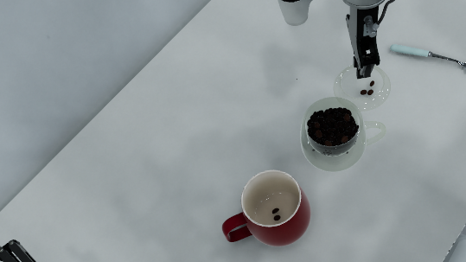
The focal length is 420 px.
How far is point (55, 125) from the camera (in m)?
0.703
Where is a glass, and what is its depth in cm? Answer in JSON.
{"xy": [312, 153], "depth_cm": 59.1}
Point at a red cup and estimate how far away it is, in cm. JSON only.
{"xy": [280, 184], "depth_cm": 60.8}
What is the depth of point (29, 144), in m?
0.683
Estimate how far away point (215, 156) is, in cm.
67.2
